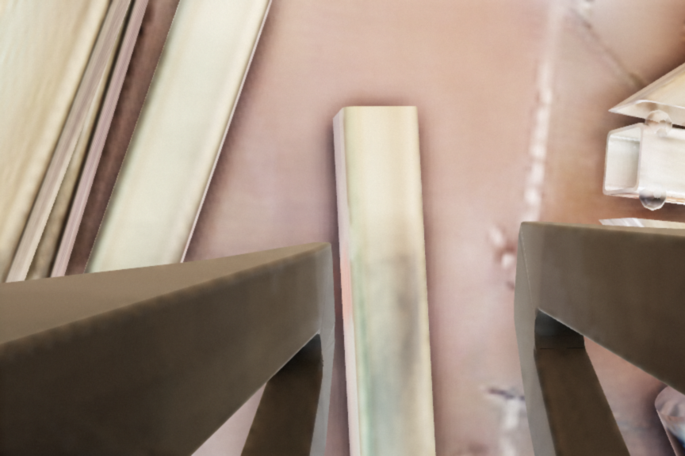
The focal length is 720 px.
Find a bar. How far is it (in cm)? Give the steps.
Position in the image: (380, 404)
Opposite edges: (341, 283), (426, 279)
Size in the image = √((426 − 341)² + (283 − 279)²) = 85 px
Physical size ≈ 1.4 cm
Distance from the camera = focal length × physical size / size in the image = 720 × 1.4 / 85 = 11.9 cm
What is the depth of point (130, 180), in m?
0.101
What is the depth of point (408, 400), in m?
0.111
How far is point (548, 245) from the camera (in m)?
0.075
